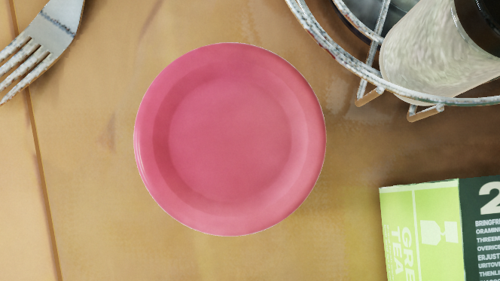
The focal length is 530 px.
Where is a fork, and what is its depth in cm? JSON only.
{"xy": [51, 21], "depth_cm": 26.3}
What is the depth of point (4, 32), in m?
0.27
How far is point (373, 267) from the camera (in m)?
0.27
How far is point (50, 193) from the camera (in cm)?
26.9
